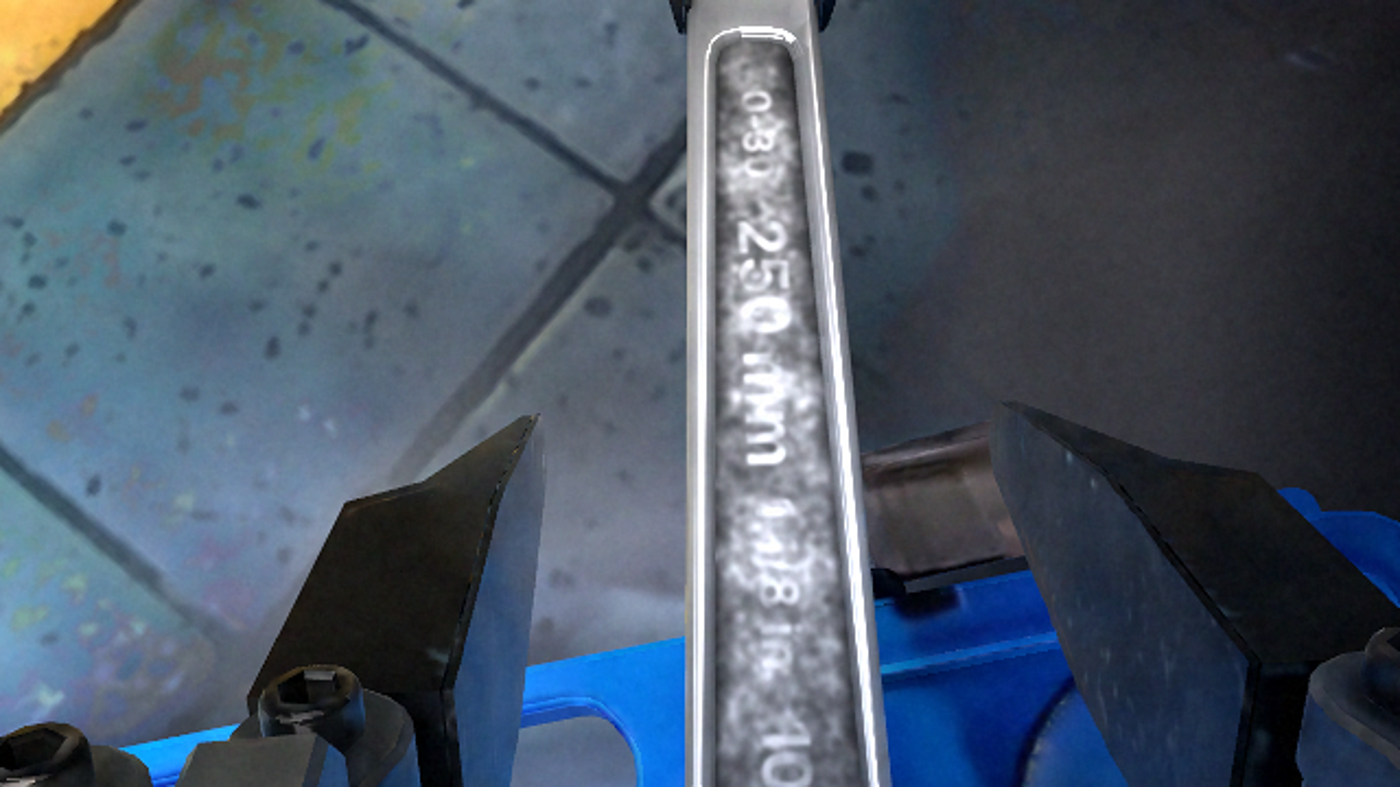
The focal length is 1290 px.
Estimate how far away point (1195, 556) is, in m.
0.088
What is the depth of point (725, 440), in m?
0.175
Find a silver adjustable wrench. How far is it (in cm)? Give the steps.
Position in the image: (786, 385)
Edge pixels: (687, 393), (853, 393)
Apparent size = 853 − 687 = 166 px
Real size ≈ 2.3 cm
Depth = focal length × real size ÷ apparent size = 1290 × 2.3 ÷ 166 = 17.9 cm
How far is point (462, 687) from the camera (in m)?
0.078
